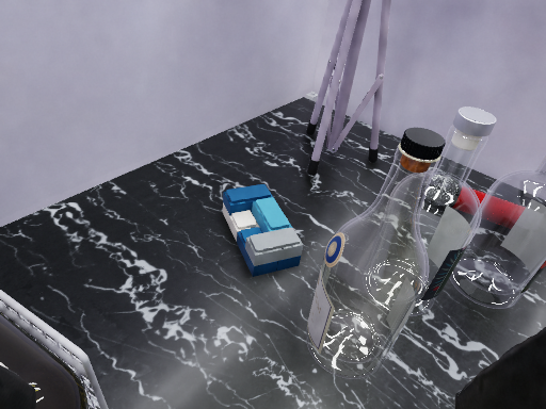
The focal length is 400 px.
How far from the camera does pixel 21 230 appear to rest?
20.14 inches

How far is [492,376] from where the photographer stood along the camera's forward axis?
70mm

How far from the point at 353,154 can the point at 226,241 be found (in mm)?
335

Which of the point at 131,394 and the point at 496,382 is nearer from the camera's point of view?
the point at 496,382

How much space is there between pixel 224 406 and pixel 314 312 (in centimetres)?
11.9

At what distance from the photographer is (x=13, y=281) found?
0.45m

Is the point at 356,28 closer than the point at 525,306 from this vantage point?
No

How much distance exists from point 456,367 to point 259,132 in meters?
0.52

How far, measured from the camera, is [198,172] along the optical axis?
25.75 inches

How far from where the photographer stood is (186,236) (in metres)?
0.53

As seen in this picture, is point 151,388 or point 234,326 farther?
point 234,326

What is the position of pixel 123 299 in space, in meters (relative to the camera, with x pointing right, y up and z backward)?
(-0.168, -0.107, -0.447)

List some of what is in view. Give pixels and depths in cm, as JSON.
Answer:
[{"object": "pale purple tripod stand", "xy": [348, 44], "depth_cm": 57.4}, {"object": "clear bottle", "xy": [374, 298], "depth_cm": 31.8}]

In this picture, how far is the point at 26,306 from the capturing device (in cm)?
42.7

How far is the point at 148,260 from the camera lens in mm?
496

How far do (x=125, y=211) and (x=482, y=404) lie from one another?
1.795 ft

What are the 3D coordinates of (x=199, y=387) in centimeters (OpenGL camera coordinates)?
(-7.0, -17.4, -38.0)

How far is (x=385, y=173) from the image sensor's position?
0.71 m
